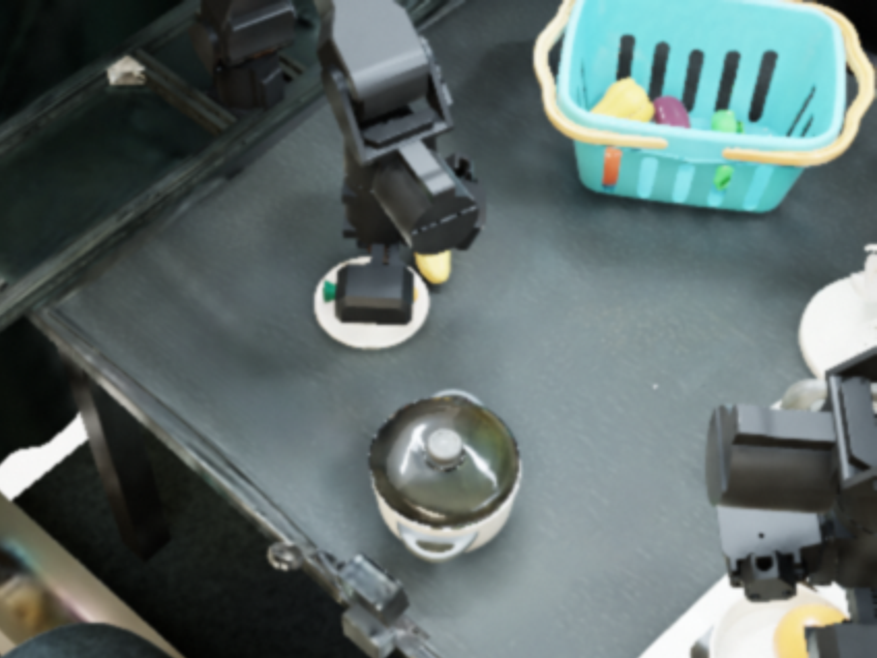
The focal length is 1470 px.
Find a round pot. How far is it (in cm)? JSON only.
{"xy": [462, 541], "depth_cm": 109.4}
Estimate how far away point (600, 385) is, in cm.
122.8
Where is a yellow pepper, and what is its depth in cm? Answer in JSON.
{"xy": [627, 100], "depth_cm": 134.8}
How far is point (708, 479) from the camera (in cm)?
83.3
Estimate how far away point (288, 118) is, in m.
1.426
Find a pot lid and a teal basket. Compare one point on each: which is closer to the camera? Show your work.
Pot lid: pixel (410, 470), depth ≈ 110.6 cm
Teal basket: pixel (807, 34), depth ≈ 131.3 cm
Depths: 110.6 < 131.3
Answer: pot lid
